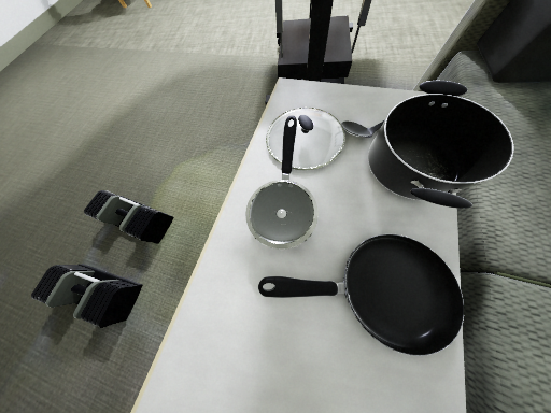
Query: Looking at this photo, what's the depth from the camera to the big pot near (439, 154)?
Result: 42.4 cm
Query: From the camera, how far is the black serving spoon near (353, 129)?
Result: 47.3 cm
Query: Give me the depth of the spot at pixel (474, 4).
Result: 56.5 cm
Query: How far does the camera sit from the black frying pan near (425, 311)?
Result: 31.7 cm
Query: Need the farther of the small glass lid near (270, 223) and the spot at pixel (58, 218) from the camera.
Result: The spot at pixel (58, 218)
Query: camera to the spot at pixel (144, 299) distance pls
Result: 80.7 cm
